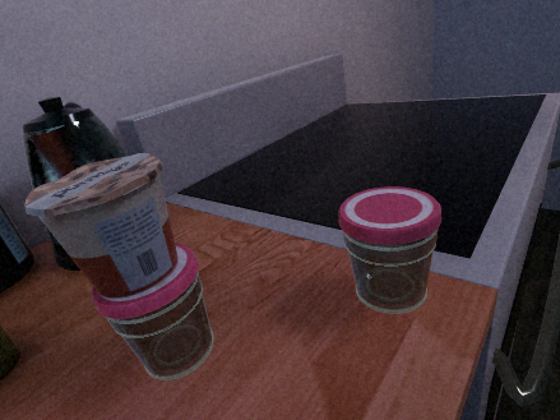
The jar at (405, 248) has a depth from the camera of 25 cm.
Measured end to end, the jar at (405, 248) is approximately 11 cm.
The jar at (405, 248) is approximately 7 cm in width.
